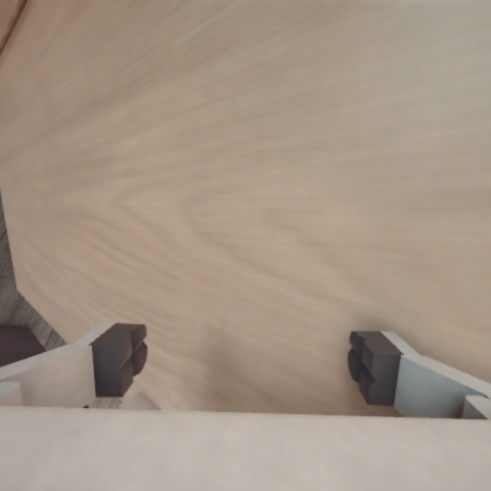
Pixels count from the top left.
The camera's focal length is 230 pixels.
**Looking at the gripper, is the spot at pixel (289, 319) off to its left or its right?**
right

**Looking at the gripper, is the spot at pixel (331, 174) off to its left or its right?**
right

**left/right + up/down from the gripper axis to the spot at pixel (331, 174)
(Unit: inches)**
right: 1.3 inches, up: 2.6 inches

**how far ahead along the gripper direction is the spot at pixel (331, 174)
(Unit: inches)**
0.5 inches

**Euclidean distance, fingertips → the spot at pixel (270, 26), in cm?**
13.3 centimetres

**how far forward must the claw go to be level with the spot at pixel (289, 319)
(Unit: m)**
0.023 metres

